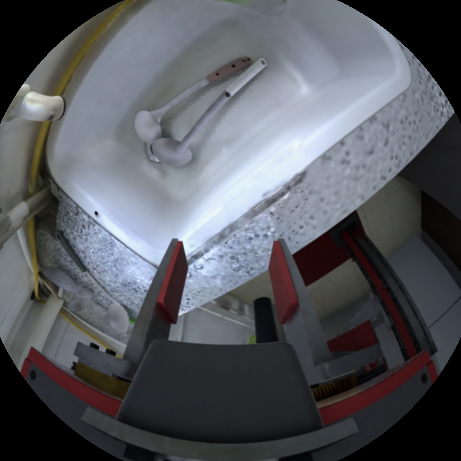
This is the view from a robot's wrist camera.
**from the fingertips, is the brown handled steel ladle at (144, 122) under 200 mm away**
no

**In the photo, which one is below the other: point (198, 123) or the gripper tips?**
the gripper tips

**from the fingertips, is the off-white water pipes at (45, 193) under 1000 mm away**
yes

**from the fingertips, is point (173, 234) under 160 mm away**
no

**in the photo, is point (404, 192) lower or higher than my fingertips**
higher

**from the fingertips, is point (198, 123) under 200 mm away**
no

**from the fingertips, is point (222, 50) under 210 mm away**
no

